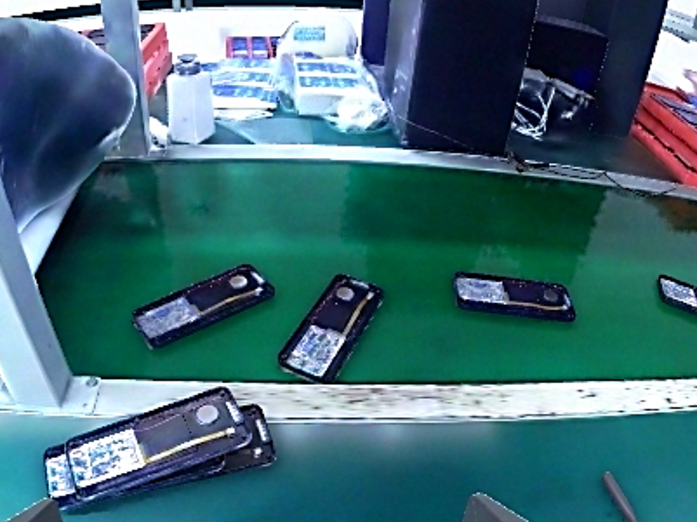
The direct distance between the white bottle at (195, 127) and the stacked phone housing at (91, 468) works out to 54.4 centimeters.
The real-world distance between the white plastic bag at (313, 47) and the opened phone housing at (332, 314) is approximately 67.4 centimeters.
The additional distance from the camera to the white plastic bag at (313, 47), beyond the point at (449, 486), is 61.5 centimeters.
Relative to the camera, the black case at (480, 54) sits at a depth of 74.0 centimeters.
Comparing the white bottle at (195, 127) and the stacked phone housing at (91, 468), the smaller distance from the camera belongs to the stacked phone housing.
